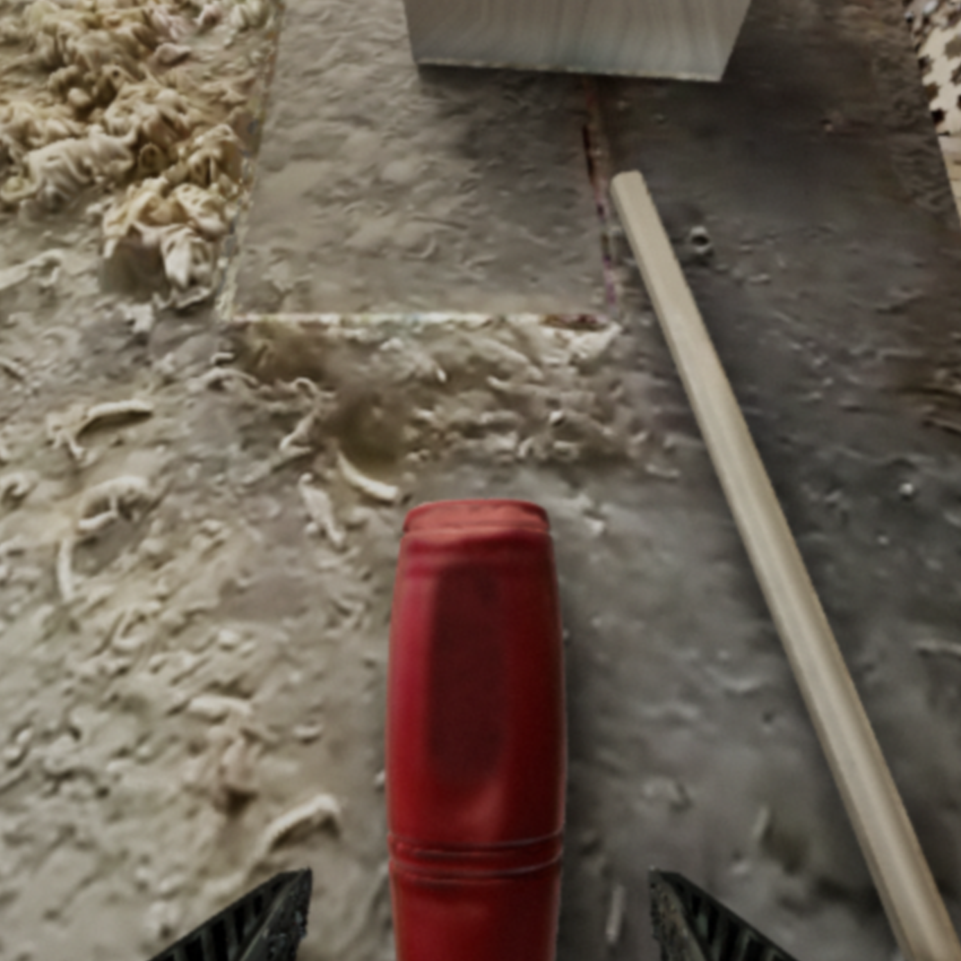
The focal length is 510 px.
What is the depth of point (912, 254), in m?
0.17
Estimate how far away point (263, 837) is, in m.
0.11
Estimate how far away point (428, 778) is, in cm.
9.2
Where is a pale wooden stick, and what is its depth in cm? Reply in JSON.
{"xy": [776, 548], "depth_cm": 12.3}
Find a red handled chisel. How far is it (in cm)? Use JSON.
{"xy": [469, 631], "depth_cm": 10.0}
